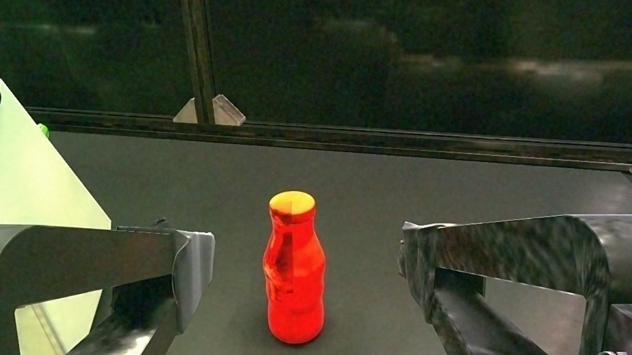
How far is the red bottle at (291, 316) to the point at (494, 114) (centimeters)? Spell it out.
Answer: thirty centimetres
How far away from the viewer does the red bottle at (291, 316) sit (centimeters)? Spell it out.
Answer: twenty centimetres
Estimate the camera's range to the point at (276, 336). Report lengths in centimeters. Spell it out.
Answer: twenty-one centimetres
